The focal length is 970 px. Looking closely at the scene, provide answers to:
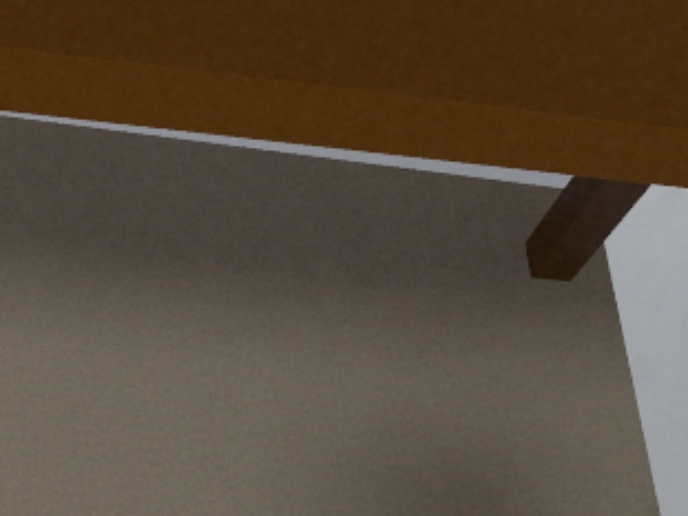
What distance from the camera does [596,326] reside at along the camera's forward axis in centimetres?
118.0

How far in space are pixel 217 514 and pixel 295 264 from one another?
0.312 meters

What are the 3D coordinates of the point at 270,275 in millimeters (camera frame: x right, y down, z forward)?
(-84, 20, 1107)

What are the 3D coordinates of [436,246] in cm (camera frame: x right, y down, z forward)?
(11.0, -1.3, 118.8)

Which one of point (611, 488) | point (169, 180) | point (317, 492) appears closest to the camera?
point (317, 492)

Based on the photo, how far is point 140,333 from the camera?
3.363 feet

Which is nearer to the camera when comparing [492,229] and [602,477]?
[602,477]

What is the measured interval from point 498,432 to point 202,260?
0.376 m

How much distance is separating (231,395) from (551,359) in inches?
14.80

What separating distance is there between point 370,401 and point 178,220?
0.998 feet

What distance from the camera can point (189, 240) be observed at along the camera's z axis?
110.6cm

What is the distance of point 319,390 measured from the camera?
104.2 cm

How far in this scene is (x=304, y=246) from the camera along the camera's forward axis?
1.140 meters

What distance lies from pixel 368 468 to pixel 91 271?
0.367 metres

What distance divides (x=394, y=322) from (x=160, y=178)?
1.065 feet

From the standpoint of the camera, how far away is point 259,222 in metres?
1.144

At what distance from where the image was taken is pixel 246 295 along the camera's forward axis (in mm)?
1084

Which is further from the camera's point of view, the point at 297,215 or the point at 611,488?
the point at 297,215

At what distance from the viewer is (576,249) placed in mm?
1149

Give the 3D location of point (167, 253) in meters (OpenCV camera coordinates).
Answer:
(-0.201, -0.005, 1.088)

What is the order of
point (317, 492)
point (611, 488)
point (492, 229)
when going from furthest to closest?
1. point (492, 229)
2. point (611, 488)
3. point (317, 492)

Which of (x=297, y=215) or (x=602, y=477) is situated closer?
(x=602, y=477)

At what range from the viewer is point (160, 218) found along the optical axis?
1113mm
